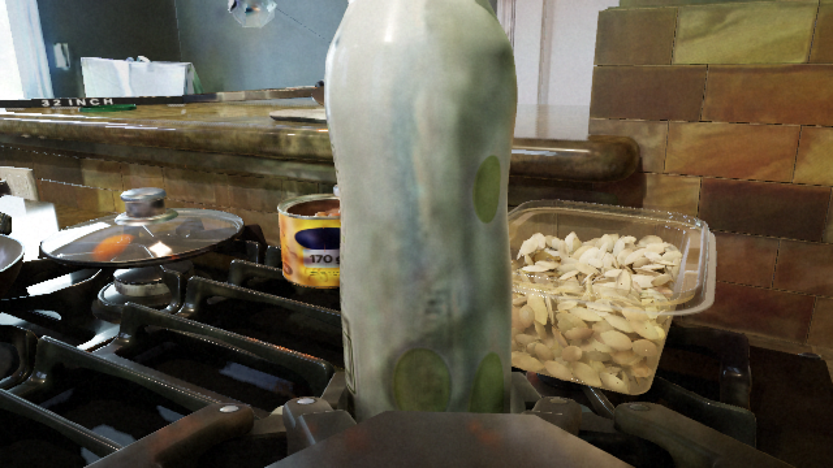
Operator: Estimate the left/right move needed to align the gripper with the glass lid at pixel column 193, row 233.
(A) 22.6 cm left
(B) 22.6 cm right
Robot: A
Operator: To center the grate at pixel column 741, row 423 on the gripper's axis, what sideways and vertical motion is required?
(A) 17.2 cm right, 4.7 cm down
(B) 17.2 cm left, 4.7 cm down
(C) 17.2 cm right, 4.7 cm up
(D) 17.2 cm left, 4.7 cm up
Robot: A
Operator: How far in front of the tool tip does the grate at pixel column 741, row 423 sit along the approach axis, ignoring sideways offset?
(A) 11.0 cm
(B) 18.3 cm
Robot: A
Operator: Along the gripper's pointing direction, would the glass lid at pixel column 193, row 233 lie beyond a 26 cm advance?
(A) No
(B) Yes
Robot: B
